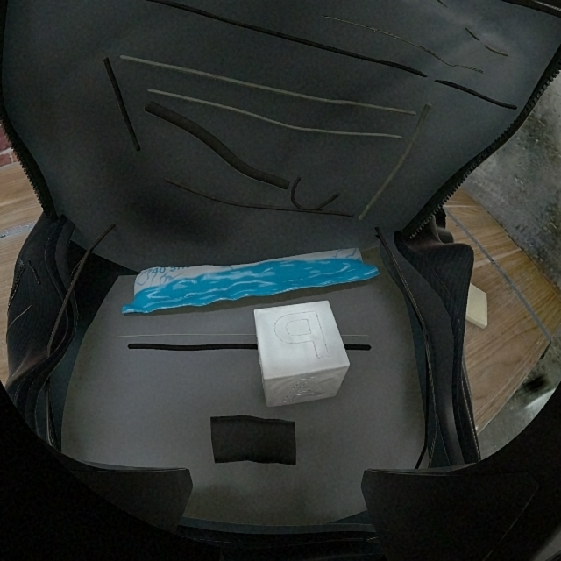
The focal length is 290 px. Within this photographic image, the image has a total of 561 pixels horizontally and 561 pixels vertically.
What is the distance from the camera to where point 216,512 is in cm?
13.9

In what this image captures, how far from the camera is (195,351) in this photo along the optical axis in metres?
0.21

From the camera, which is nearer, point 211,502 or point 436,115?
point 436,115

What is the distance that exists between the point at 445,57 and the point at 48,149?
0.23 m

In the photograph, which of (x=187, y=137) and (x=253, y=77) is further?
(x=187, y=137)

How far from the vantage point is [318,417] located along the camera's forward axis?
191 millimetres

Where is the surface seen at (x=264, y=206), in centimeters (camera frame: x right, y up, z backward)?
(-1.1, 5.0, -19.0)

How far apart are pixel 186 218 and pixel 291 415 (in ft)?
0.52

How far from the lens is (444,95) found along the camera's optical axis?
0.10 meters

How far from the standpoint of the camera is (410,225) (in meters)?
0.22

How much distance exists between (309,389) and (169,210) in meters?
0.15

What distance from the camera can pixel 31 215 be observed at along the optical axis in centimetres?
32.3

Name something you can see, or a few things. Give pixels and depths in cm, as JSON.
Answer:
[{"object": "white block", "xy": [319, 366], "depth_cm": 16.3}]

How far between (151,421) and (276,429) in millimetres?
88

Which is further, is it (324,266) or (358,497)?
(324,266)

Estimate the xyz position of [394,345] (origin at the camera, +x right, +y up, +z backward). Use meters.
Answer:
(0.094, -0.054, -0.221)

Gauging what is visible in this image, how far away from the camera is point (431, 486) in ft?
0.17

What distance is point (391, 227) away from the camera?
8.94 inches
